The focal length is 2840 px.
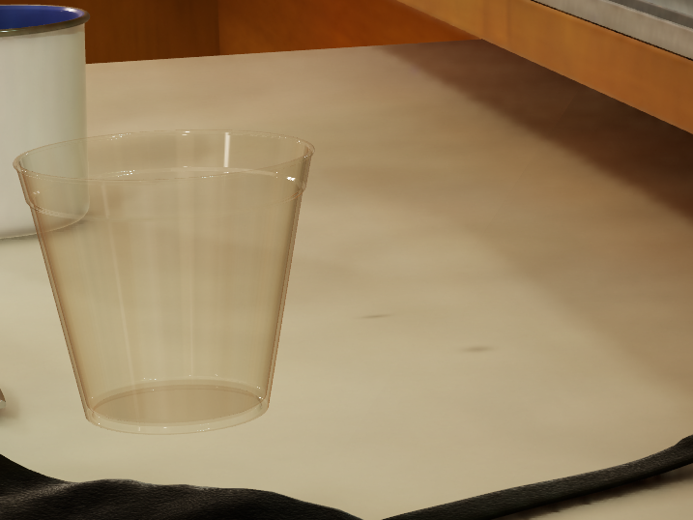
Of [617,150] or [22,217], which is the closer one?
[22,217]

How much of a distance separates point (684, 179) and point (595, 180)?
0.039 meters

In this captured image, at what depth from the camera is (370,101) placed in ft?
4.949

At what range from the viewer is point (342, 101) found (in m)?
1.512

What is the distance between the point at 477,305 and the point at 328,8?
69.40 inches

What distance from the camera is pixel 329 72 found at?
1.620 m

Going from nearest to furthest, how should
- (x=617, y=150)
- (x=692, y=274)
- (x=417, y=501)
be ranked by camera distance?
(x=417, y=501) → (x=692, y=274) → (x=617, y=150)

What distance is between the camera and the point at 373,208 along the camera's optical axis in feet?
3.962

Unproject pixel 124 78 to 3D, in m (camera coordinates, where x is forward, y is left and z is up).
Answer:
(1.628, 0.128, 0.104)

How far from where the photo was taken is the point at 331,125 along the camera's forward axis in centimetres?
143.3

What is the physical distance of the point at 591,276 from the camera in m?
1.057

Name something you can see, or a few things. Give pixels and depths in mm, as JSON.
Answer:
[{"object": "clear plastic cup", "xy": [199, 281], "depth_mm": 840}]

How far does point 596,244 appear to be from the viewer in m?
1.116

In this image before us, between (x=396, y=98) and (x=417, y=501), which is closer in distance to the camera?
(x=417, y=501)

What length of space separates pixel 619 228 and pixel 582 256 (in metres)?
0.056

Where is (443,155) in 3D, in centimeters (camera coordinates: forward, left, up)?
(133.3, -4.5, 4.9)

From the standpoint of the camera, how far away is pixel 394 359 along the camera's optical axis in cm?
94.2
